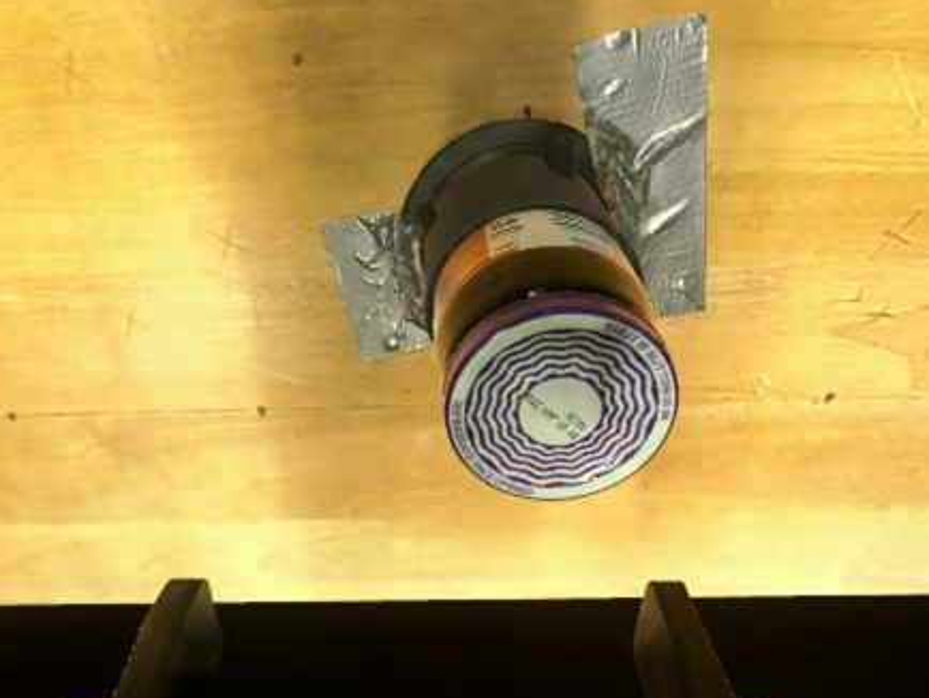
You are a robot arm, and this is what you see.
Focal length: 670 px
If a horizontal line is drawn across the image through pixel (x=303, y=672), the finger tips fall above it.
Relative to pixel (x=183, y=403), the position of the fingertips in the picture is lower.
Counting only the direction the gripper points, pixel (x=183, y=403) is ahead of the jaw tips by 0.190 m.
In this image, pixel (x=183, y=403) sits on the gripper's left.
